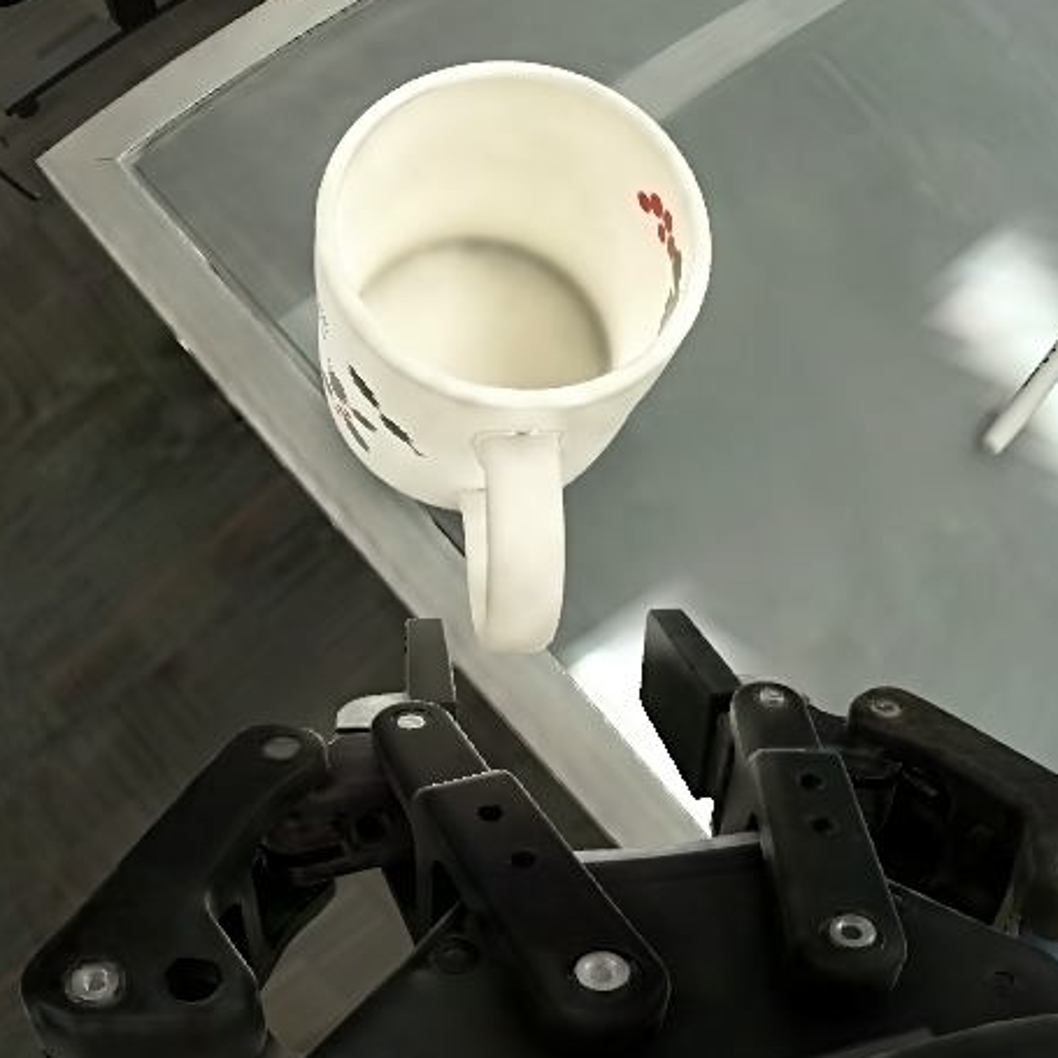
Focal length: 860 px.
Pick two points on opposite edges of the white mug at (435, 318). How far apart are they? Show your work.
Actual span ≈ 7.6 cm
Endpoints: (314, 264), (632, 406)
Apparent span = √((632 - 314)² + (406 - 264)²) = 348 px
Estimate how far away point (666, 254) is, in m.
0.20
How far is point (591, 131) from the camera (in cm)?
19.7
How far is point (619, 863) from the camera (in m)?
0.09
